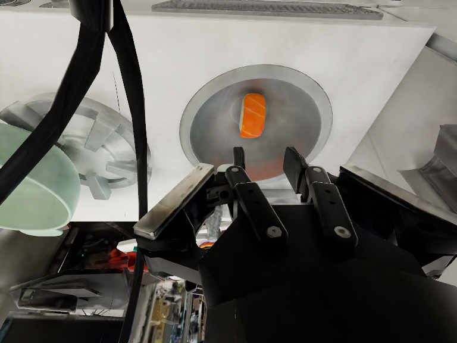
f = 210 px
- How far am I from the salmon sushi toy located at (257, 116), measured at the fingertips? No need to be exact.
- The fingertips are 0.09 m from the salmon sushi toy located at (257, 116).
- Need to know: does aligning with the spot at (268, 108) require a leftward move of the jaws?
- No.
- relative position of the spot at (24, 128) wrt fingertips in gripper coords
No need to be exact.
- About 0.21 m left, 0.02 m up and 0.02 m forward.
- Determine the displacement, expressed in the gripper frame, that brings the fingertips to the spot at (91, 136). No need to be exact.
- It's 0.16 m left, 0.01 m up and 0.03 m forward.
